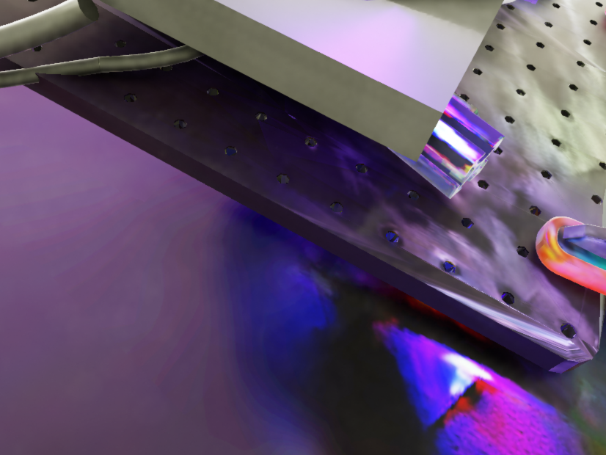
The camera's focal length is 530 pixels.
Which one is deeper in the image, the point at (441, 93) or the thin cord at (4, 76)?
the thin cord at (4, 76)

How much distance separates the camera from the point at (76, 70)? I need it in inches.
9.1 in

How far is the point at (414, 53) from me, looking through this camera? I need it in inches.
8.1 in

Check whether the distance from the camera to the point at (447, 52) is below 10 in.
yep

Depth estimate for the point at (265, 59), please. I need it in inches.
8.3 in

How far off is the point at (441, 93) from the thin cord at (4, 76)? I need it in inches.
7.1 in

